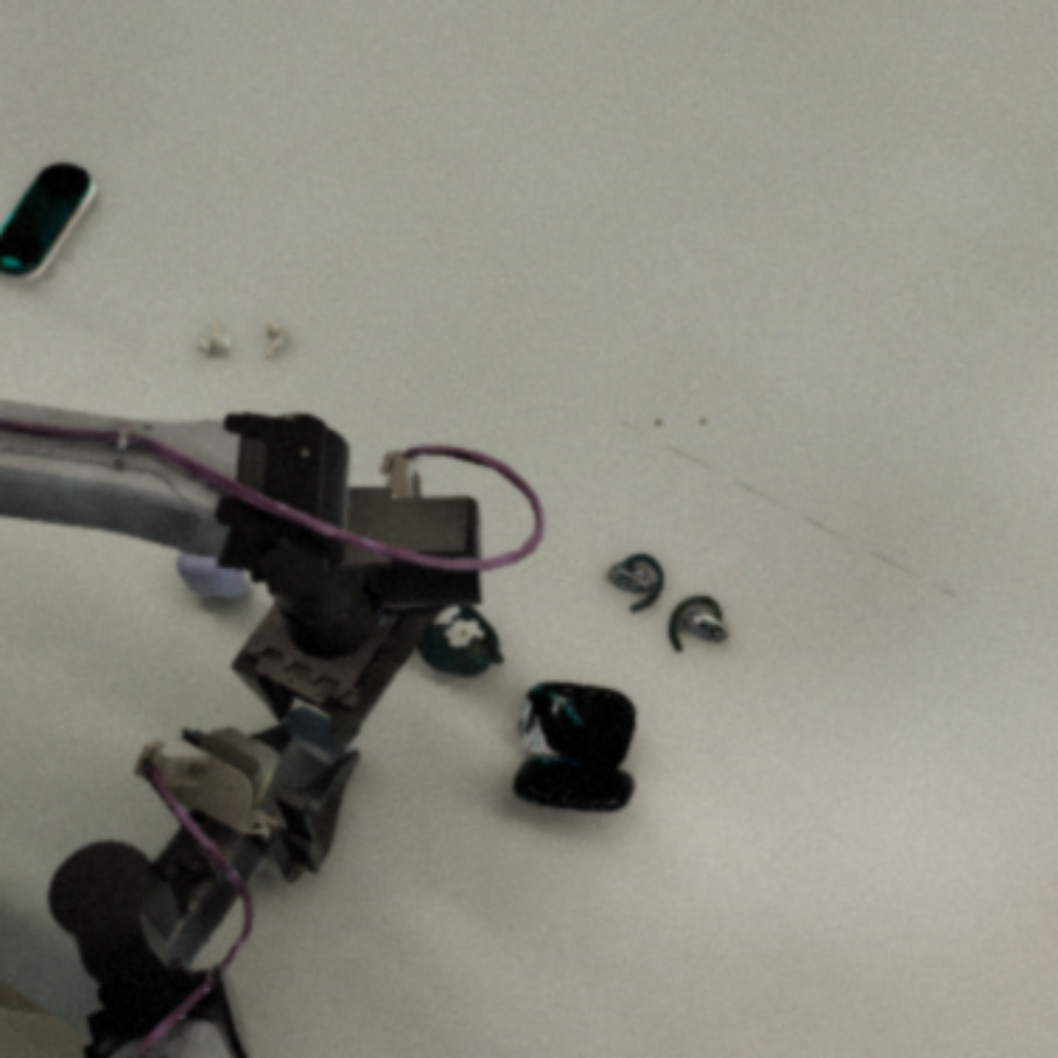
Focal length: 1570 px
[INFO] gripper opening for the open black earbud case located at (577,773): 7 cm
[INFO] the black oblong gadget located at (60,202) width estimate: 5 cm
[INFO] closest between the black oblong gadget located at (60,202) and the open black earbud case located at (577,773): the open black earbud case
